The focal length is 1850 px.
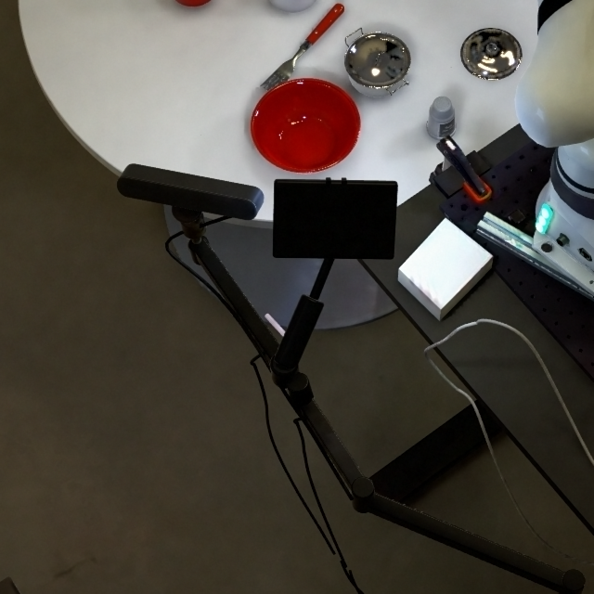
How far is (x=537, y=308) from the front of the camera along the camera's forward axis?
2539 mm

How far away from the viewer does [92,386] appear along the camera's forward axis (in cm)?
345.9

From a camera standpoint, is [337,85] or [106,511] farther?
[106,511]

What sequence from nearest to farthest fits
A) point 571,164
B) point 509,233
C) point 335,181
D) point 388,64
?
1. point 335,181
2. point 571,164
3. point 509,233
4. point 388,64

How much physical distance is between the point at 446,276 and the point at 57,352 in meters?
1.168

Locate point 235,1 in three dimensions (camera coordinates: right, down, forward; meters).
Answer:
(-0.098, -0.467, 2.930)

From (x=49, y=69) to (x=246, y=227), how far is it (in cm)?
76.0

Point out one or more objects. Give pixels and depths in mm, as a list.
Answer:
- fork (285,69): 2868 mm
- white box (447,278): 2534 mm
- small silver pot (357,86): 2831 mm
- red bowl (288,113): 2819 mm
- grey container (439,127): 2773 mm
- silver lid (506,51): 2851 mm

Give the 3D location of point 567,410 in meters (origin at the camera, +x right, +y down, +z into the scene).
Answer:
(0.358, 0.150, 2.451)

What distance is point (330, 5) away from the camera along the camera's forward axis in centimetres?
291.8

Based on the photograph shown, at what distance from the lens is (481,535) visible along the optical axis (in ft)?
10.823

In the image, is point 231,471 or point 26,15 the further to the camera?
point 231,471

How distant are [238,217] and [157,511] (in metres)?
1.268

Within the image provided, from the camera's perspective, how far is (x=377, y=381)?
3435 millimetres

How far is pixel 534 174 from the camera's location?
262.8 centimetres

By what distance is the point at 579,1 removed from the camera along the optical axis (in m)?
2.195

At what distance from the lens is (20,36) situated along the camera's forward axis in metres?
3.801

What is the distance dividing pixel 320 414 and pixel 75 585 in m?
1.224
